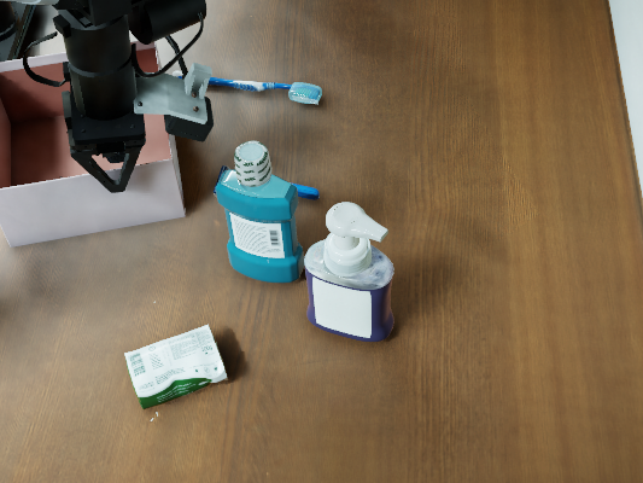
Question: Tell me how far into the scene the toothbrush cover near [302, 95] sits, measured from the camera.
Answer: ~120.5 cm

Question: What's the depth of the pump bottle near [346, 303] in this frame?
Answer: ~95.8 cm

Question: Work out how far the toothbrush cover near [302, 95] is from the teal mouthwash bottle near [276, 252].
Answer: ~26.2 cm

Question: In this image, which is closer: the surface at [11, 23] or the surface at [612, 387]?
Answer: The surface at [612, 387]

